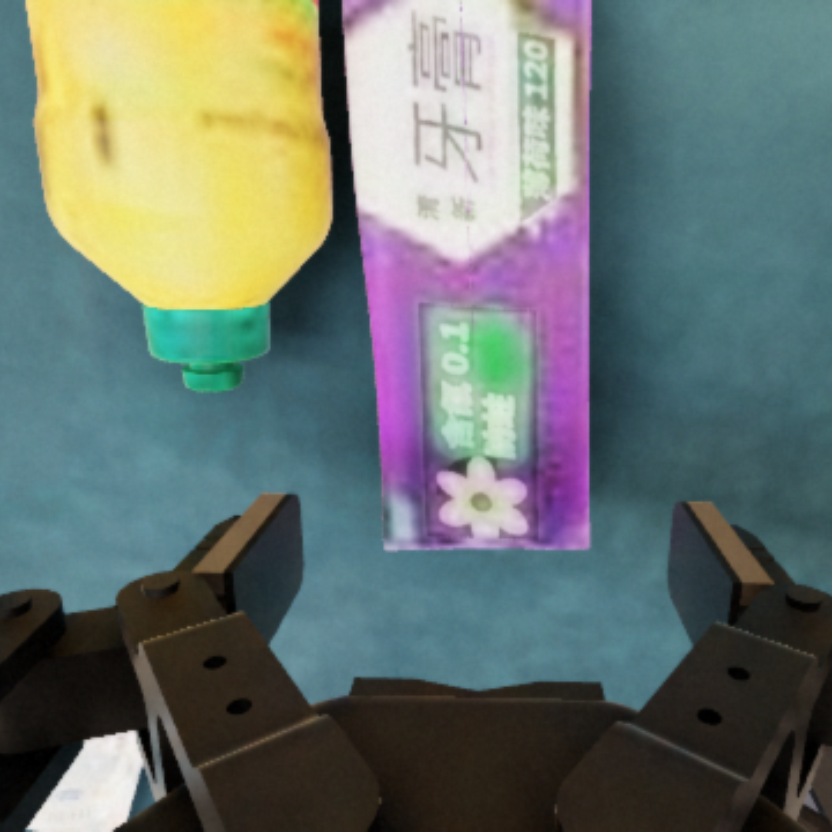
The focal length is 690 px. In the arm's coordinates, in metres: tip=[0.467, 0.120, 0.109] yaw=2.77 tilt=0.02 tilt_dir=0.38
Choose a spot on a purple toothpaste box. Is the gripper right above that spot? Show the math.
Purple toothpaste box: at (502, 419)
Where the gripper would land: (489, 493)
Error right in the picture ≈ 0.003 m
Error up in the picture ≈ 0.019 m
Picture right, in the arm's axes = (cos(yaw), sin(yaw)) = (cos(2.77), sin(2.77)) = (-0.932, 0.363)
Picture up, in the arm's axes = (-sin(yaw), cos(yaw)) = (-0.363, -0.932)
Move = error right × picture right + error up × picture up = 0.003 × (-0.932, 0.363) + 0.019 × (-0.363, -0.932) = (-0.010, -0.017) m
Goal = tip + move = (0.467, 0.120) + (-0.010, -0.017) = (0.457, 0.103) m
Distance to move = √((-0.010)² + (-0.017)²) = 0.01972 m
Lined up (within 0.02 m)? 0.01972 < 0.02, so yes
